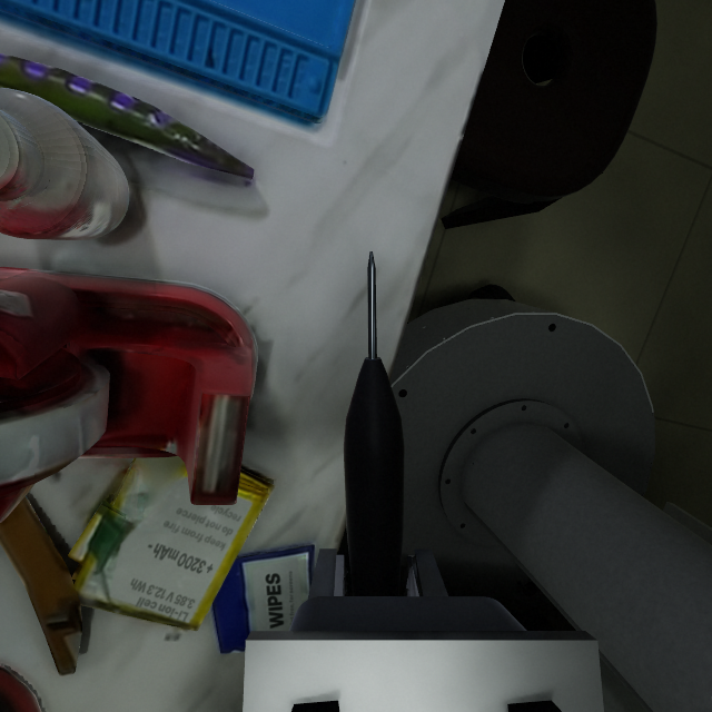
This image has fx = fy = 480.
**What's the distance between the gripper's fingertips and the translucent plastic bottle seen at (80, 188)?**
Around 5.2 inches

**What's the distance between the gripper's fingertips and the battery seen at (129, 569)?**
Around 6.0 inches

